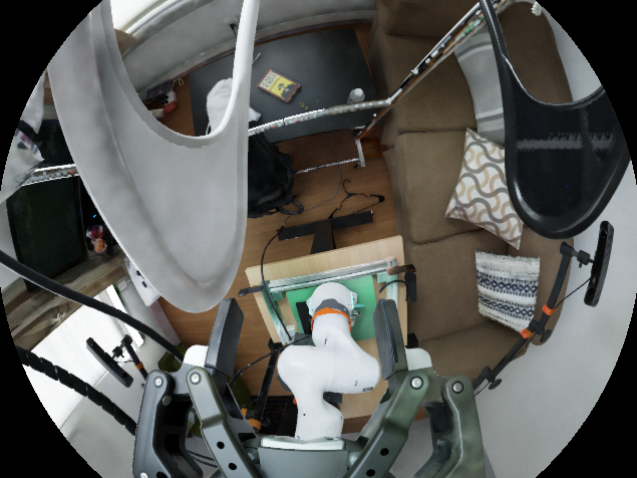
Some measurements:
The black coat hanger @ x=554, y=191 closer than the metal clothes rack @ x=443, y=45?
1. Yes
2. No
1. Yes
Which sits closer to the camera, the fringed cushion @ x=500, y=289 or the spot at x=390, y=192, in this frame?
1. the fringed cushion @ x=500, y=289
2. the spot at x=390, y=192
1. the fringed cushion @ x=500, y=289
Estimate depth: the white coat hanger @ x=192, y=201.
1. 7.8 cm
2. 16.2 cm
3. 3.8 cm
3. 3.8 cm
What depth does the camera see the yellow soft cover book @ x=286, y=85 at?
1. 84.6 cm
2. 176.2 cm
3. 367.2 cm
1. 84.6 cm
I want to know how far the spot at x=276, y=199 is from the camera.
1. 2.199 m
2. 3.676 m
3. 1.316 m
3. 1.316 m
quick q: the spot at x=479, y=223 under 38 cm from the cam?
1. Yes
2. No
2. No
